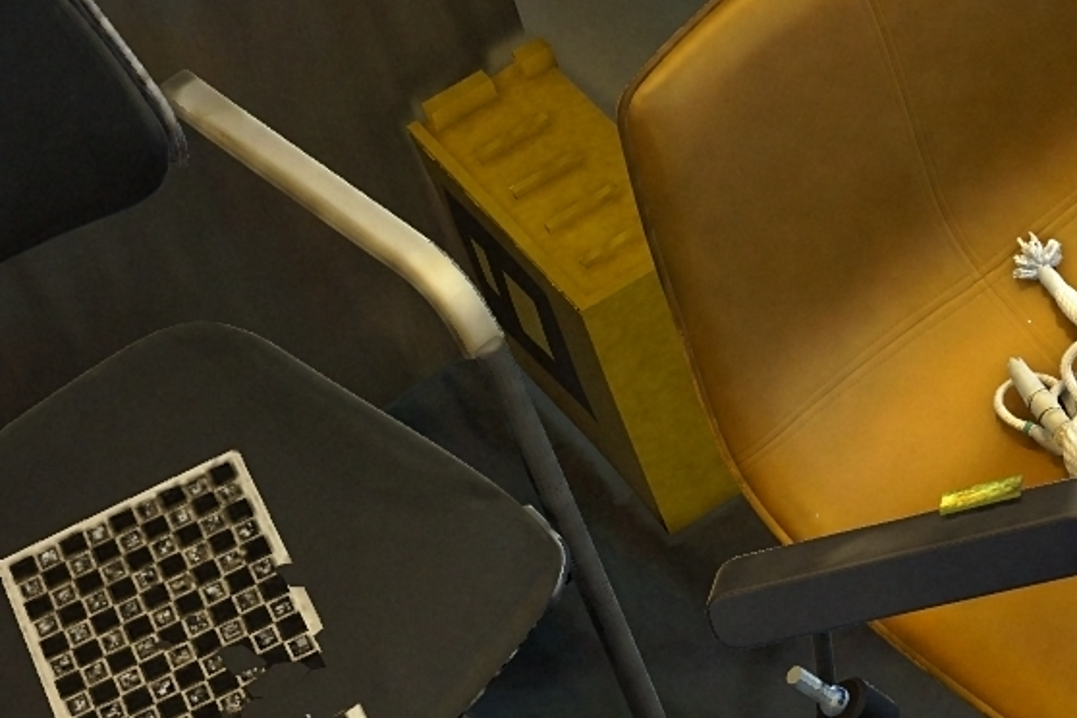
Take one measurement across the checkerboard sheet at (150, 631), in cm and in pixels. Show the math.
Physical span ≈ 18.1 cm
Edges: (42, 684), (275, 572)
Apparent span = √((275 − 42)² + (684 − 572)²) = 259 px
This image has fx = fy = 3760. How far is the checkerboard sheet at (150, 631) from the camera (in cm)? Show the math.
Depth = focal length × physical span / apparent span = 3760 × 18.1 / 259 = 262.8 cm
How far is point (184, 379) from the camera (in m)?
2.81
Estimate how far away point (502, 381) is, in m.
2.56
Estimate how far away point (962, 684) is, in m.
2.12
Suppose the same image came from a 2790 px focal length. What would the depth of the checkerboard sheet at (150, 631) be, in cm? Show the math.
Depth = focal length × physical span / apparent span = 2790 × 18.1 / 259 = 195.0 cm
